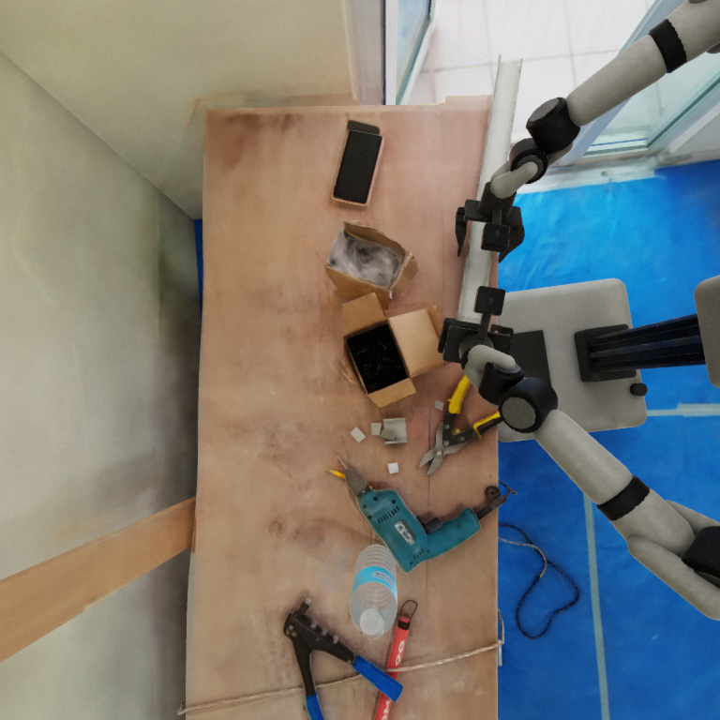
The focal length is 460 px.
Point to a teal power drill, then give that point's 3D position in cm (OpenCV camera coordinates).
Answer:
(400, 541), at (7.6, 33.6, 84.4)

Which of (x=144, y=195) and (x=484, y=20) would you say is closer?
(x=144, y=195)

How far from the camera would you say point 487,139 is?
931 millimetres

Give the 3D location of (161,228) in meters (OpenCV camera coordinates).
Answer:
(-0.626, -0.416, 1.438)

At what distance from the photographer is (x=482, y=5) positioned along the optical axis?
1.74 meters

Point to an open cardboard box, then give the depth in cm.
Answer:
(418,346), 85.9 cm

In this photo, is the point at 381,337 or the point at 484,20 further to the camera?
the point at 484,20

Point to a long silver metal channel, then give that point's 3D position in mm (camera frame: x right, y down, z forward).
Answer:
[493, 144], at (279, -449, 950)

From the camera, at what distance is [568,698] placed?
1541 millimetres

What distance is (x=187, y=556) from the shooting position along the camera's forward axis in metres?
1.39

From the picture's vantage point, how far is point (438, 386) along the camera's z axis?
0.92 m

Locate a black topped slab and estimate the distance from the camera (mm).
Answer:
(356,146), 950 mm

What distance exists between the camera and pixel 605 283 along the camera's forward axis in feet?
4.68

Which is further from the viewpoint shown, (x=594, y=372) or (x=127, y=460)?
(x=594, y=372)

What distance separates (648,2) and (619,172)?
69.1 cm

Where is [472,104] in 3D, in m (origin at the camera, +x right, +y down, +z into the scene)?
(0.238, -0.542, 0.967)

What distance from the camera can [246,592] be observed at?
0.92 metres

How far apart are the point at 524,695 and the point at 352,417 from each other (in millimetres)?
1327

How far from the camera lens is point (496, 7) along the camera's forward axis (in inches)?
68.45

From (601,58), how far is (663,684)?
7.303ft

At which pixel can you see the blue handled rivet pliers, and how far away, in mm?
[317, 637], 877 mm

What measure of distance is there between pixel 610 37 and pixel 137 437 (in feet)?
7.01
